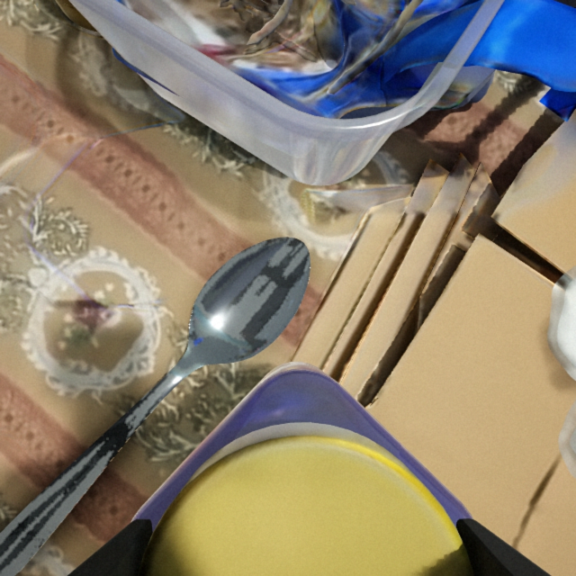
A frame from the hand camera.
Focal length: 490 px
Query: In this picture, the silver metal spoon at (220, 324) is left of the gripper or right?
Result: Hmm, left.
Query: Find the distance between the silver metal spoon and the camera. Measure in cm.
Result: I'd estimate 21.7 centimeters.
